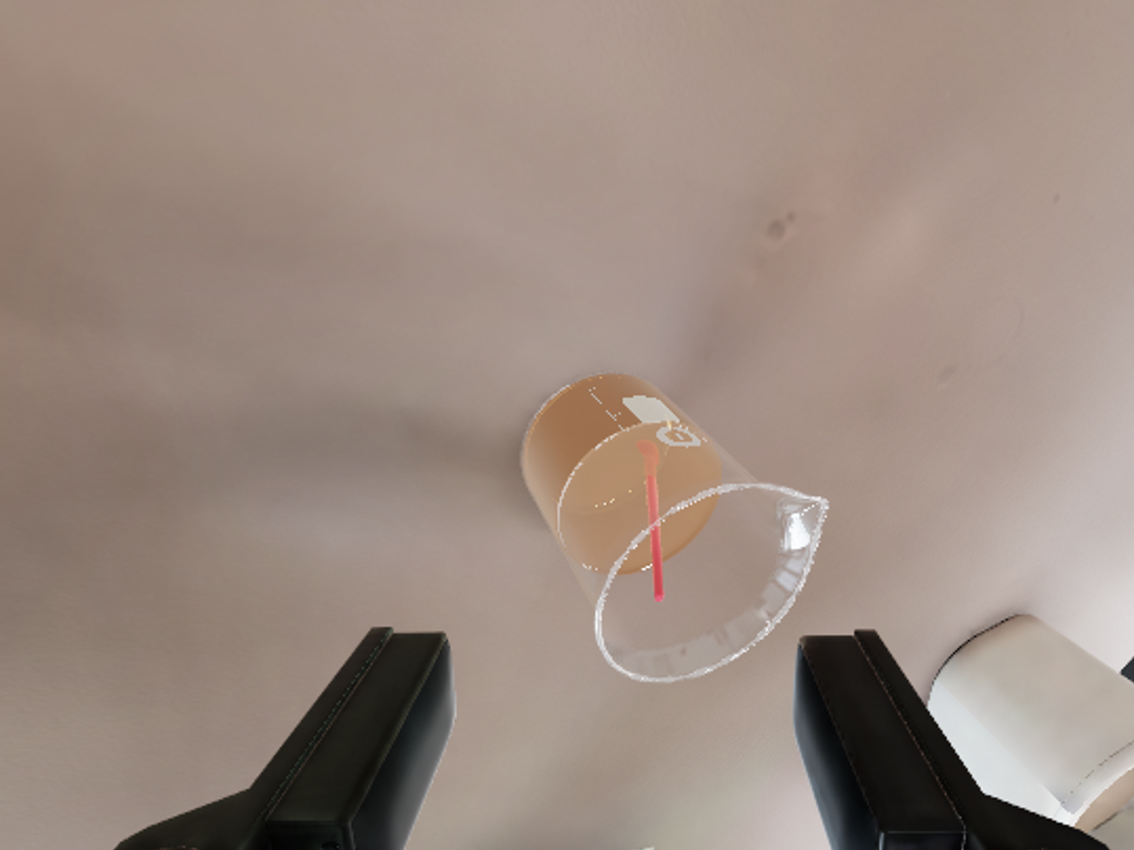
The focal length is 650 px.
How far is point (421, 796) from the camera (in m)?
0.103
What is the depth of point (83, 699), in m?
0.238
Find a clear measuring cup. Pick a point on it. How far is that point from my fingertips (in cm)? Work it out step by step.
Where the fingertips would meet: pixel (625, 648), depth: about 13.8 cm
Clear measuring cup: pixel (625, 478), depth: about 20.2 cm
Ahead = object depth - fingertip depth = 20.2 - 13.8 = 6.4 cm
Right of the fingertips: about -0.2 cm
Down from the fingertips: about -3.3 cm
Distance = sqrt(ahead^2 + right^2 + down^2) = sqrt(6.4^2 + (-0.2)^2 + (-3.3)^2) = 7.2 cm
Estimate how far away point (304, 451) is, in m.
0.228
